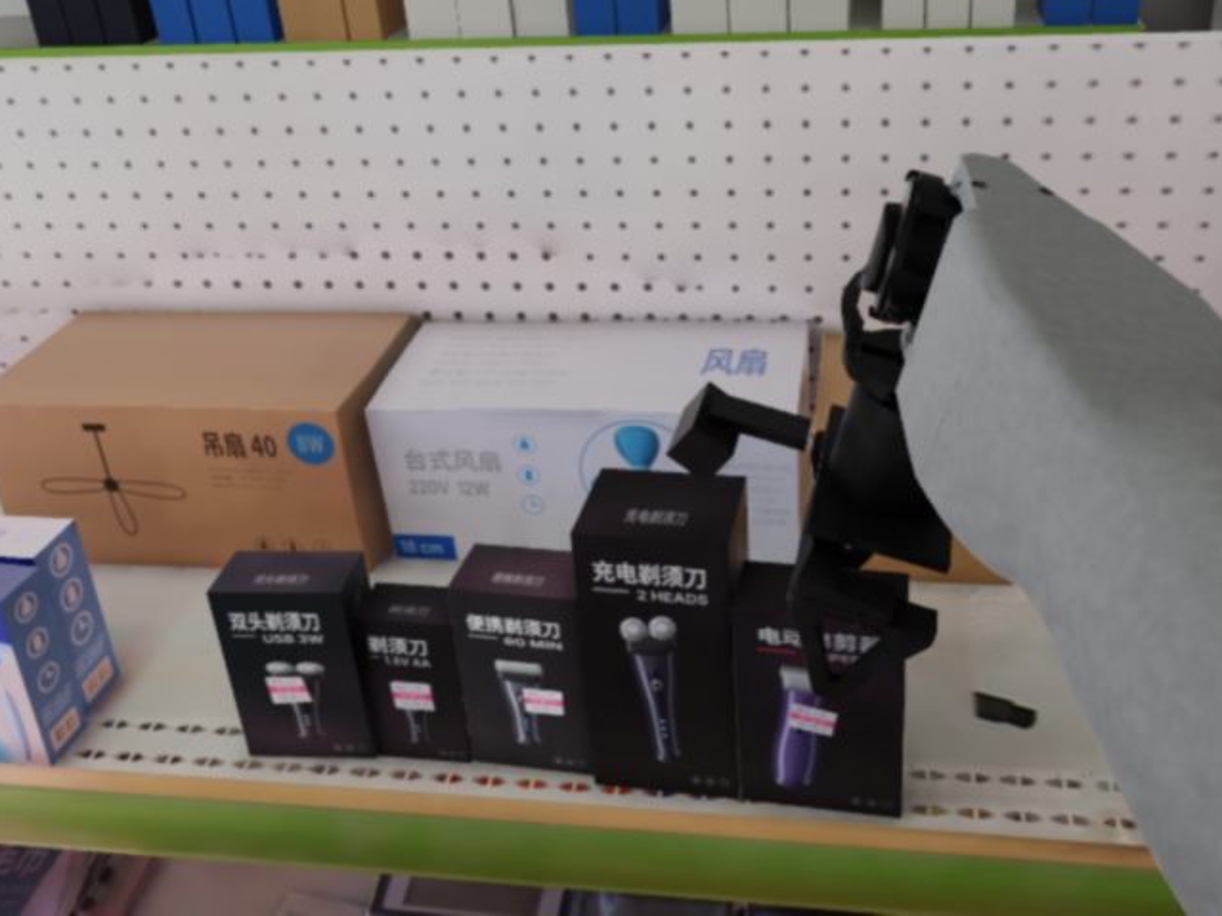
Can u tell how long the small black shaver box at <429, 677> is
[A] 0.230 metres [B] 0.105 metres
B
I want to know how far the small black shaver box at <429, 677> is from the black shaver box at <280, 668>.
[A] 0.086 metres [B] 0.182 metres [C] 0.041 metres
A
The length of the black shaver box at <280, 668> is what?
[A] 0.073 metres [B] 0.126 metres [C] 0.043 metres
B
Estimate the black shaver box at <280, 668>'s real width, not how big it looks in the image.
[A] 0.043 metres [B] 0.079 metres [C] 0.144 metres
B
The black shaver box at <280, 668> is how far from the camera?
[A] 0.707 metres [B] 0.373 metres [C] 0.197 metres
A
